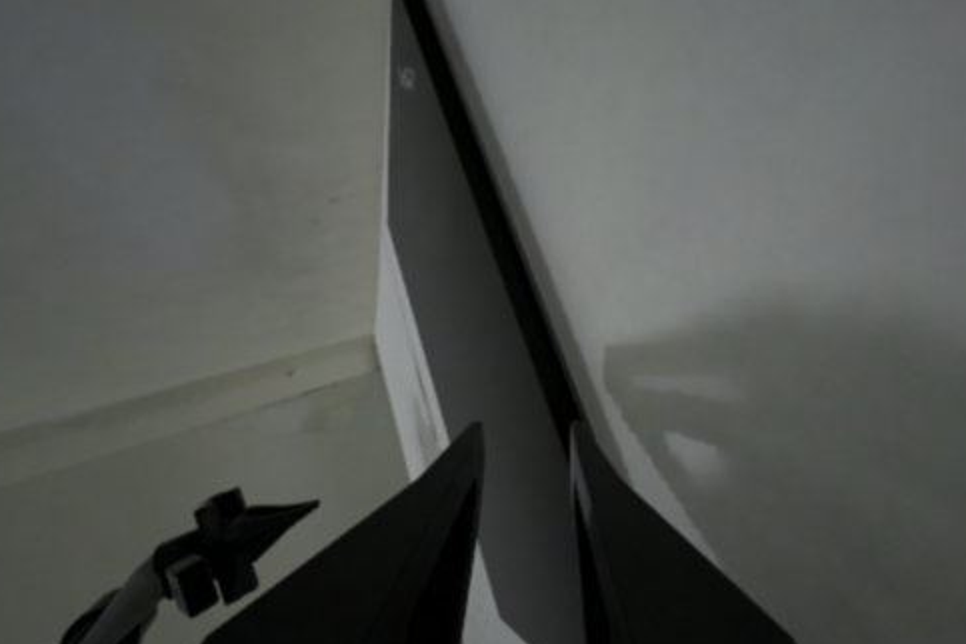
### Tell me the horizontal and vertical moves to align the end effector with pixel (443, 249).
4.7 centimeters to the left, 1.5 centimeters up

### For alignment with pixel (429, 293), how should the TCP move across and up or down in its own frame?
6.9 centimeters to the left, 2.9 centimeters down

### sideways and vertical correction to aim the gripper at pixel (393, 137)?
9.1 centimeters to the left, 5.9 centimeters up

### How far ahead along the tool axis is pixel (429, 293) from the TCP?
15.8 centimeters

